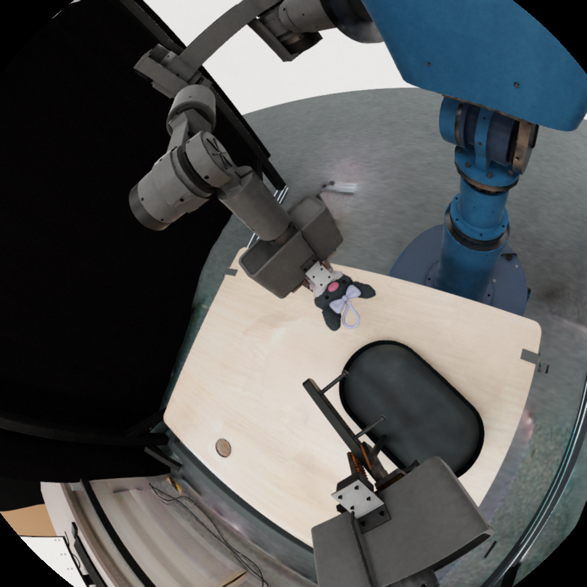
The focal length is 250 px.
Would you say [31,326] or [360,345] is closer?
[360,345]

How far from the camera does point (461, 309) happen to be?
0.411 m

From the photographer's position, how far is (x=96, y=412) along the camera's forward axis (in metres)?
1.083

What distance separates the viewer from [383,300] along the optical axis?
0.494m

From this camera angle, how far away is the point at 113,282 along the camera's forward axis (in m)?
1.113

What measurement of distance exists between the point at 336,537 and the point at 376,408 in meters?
0.291

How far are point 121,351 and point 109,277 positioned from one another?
1.428 feet

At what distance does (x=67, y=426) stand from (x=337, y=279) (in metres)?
1.428

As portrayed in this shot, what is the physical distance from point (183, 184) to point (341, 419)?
0.955ft

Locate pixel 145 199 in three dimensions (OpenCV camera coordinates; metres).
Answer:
(-0.140, -0.089, 0.199)

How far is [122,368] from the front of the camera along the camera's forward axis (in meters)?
1.205

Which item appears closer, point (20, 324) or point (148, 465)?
point (20, 324)

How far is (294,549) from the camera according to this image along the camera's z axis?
2.445ft

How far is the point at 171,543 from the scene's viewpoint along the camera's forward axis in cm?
80.8

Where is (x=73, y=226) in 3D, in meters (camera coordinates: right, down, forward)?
(-1.120, -0.339, 0.906)

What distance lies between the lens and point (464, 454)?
0.977 ft

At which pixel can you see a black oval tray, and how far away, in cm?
(438, 415), 35.0 cm

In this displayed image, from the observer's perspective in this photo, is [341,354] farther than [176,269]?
No
